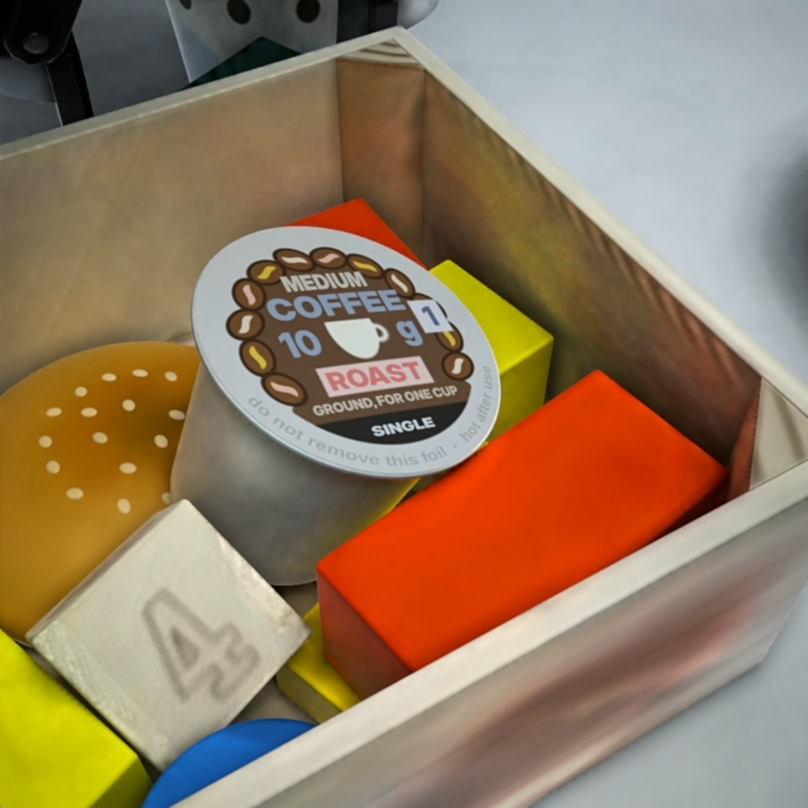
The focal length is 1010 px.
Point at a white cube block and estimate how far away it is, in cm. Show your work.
Pixel: (137, 662)
Endpoints: (96, 709), (247, 563)
Apparent size = sqrt((247 - 96)**2 + (709 - 563)**2) = 210 px
Real size ~ 2.9 cm
Distance from the camera = focal length * real size / apparent size = 1010 * 2.9 / 210 = 13.9 cm
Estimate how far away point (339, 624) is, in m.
0.15
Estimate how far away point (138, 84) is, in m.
0.31
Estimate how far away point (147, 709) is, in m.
0.14
